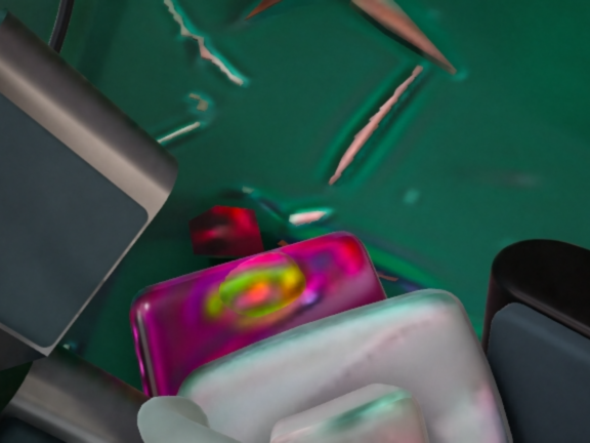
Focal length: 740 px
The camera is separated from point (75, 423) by 10 centimetres.
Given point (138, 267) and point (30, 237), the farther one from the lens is point (138, 267).
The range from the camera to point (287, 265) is 15 centimetres.
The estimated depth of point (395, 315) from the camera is 9 centimetres.
